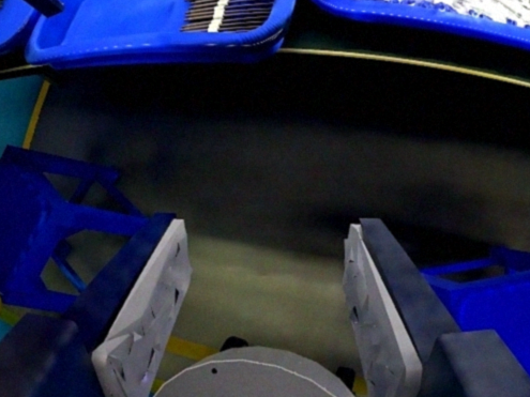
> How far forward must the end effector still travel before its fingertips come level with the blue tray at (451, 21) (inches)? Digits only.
8.1
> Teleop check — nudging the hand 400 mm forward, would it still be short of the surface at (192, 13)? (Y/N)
N
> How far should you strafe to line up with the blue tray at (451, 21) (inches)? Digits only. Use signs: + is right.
5.2
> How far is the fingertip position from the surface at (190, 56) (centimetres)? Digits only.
27.1
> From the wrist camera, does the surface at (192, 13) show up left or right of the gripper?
left
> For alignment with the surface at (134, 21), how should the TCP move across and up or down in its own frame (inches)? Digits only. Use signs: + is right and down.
(-6.1, -3.8)
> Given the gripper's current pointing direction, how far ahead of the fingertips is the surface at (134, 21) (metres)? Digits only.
0.313
